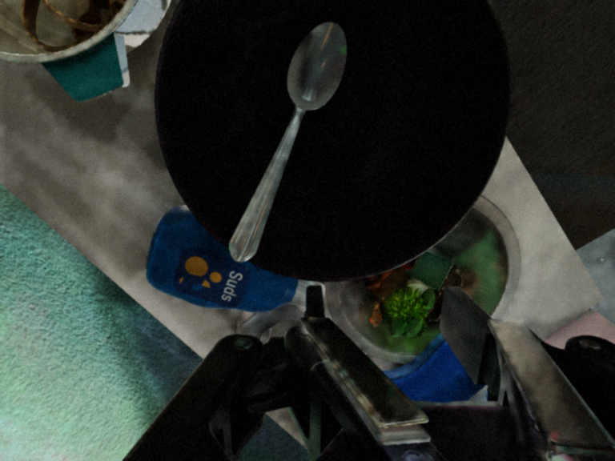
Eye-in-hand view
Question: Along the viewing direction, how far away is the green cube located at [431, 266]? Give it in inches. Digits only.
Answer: 14

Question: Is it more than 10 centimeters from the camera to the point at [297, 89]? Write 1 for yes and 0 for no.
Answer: 1

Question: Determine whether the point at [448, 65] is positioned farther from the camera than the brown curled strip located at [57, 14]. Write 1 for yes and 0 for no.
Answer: 1

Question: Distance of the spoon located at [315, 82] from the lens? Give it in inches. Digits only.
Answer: 9

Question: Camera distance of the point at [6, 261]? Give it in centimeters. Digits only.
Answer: 50

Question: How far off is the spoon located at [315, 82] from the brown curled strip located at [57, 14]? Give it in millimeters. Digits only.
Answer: 130

